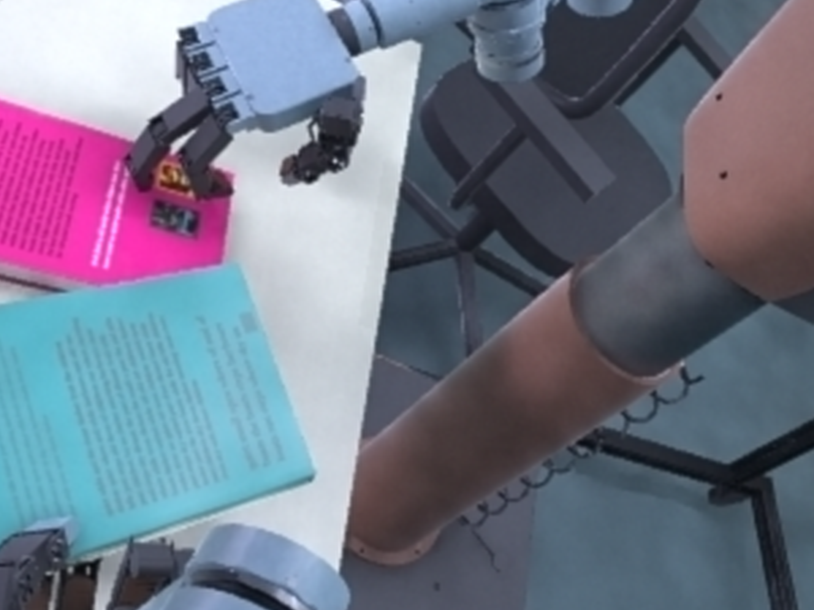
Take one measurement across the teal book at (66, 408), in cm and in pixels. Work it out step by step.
Actual span ≈ 17.2 cm
Edges: (29, 298), (114, 552)
Span in the image = √((114 − 29)² + (552 − 298)²) = 268 px
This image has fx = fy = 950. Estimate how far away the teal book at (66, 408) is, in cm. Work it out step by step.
Depth = focal length × actual span / span in the image = 950 × 17.2 / 268 = 61.0 cm
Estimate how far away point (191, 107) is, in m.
0.737
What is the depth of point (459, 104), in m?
1.670
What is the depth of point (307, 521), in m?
0.753
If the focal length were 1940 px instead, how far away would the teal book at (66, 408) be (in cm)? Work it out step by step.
Depth = focal length × actual span / span in the image = 1940 × 17.2 / 268 = 124.5 cm
